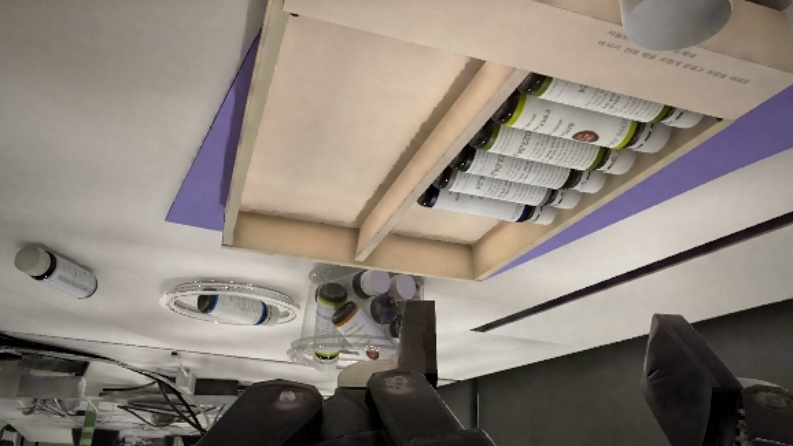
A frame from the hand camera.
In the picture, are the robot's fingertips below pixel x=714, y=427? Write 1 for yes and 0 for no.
0

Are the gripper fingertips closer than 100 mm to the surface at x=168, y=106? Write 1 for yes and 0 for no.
0

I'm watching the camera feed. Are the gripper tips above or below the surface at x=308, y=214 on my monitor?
below

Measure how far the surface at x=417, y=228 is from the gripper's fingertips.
about 302 mm

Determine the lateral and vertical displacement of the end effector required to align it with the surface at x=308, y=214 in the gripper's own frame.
102 mm to the left, then 49 mm down

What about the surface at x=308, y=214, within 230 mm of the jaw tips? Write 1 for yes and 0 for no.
0

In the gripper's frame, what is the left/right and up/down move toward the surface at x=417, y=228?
31 mm to the left, then 64 mm down

